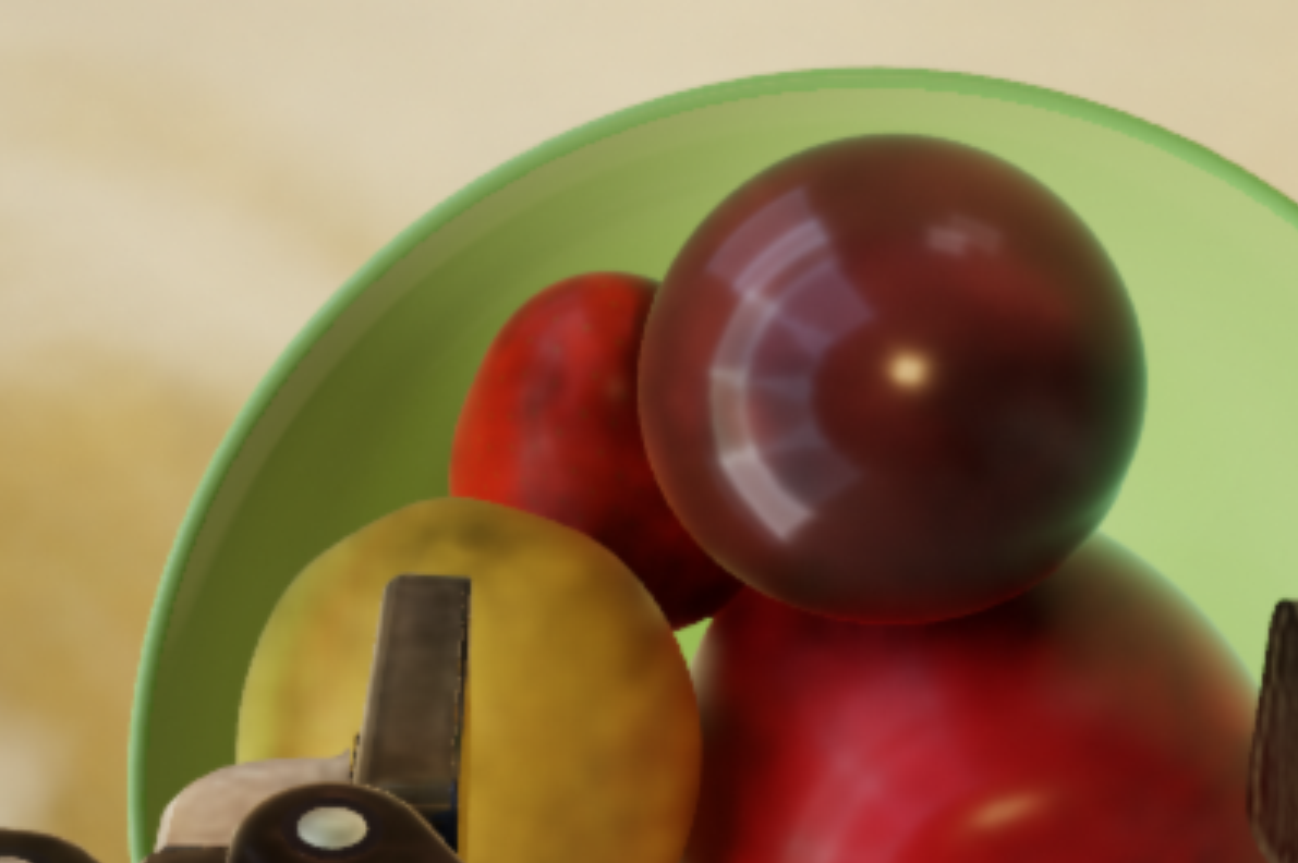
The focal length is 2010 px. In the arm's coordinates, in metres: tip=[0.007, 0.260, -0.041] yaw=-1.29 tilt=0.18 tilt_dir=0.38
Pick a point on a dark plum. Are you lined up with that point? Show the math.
Dark plum: at (854, 436)
Where the gripper would land: (801, 572)
Error right in the image ≈ 0.003 m
Error up in the image ≈ 0.016 m
Image right, in the arm's axes = (cos(yaw), sin(yaw)) = (cos(-1.29), sin(-1.29)) = (0.277, -0.961)
Image up, in the arm's axes = (-sin(yaw), cos(yaw)) = (0.961, 0.277)
Move = error right * image right + error up * image up = 0.003 * (0.277, -0.961) + 0.016 * (0.961, 0.277) = (0.016, 0.002) m
Goal = tip + move = (0.007, 0.260) + (0.016, 0.002) = (0.023, 0.262) m
Distance to move = sqrt(0.016^2 + 0.002^2) = 0.016 m
Lined up (within 0.02 m)? 0.016 < 0.02, so yes
